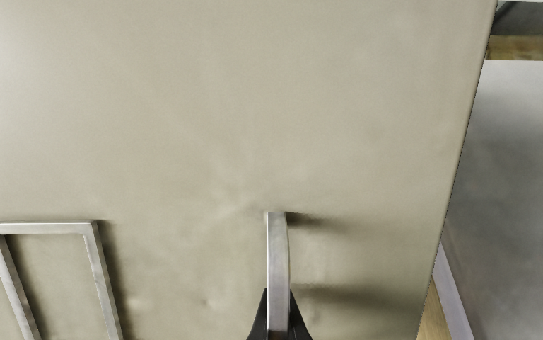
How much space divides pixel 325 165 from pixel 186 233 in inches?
3.18

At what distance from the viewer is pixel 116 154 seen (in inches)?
3.66

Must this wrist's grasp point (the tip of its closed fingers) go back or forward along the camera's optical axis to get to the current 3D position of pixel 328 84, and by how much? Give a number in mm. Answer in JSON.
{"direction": "back", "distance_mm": 20}

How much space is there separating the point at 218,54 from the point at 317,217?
9.0cm

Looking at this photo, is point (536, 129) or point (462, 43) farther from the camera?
point (536, 129)

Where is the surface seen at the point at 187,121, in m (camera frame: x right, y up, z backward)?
(-0.039, 0.022, -0.090)

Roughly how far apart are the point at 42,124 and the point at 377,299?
0.197 meters

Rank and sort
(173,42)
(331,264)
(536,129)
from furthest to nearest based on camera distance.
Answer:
(536,129), (331,264), (173,42)

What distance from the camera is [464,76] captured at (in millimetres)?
89

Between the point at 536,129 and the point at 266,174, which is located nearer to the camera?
the point at 266,174

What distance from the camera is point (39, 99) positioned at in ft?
0.283

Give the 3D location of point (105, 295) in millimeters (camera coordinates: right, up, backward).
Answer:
(-91, -69, -108)

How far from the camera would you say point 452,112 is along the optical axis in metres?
0.093

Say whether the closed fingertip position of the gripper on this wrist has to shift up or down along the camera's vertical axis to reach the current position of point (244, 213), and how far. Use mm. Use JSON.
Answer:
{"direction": "up", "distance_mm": 48}

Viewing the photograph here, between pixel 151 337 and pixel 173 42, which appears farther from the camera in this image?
pixel 151 337

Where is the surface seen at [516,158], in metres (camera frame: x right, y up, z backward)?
(0.462, 0.022, -0.370)

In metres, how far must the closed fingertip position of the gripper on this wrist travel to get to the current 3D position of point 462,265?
0.343

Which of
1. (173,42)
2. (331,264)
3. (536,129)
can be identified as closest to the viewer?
(173,42)

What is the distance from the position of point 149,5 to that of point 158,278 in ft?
0.433

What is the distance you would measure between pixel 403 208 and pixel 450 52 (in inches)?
2.95

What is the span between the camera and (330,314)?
0.120 metres

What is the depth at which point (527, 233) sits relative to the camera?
31.3cm

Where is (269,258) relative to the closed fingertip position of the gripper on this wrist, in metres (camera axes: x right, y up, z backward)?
(-0.005, 0.036, 0.031)

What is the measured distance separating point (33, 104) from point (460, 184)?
51.2 centimetres

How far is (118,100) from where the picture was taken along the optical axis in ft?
0.287

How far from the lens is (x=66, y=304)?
0.113 meters

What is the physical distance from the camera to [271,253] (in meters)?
0.078
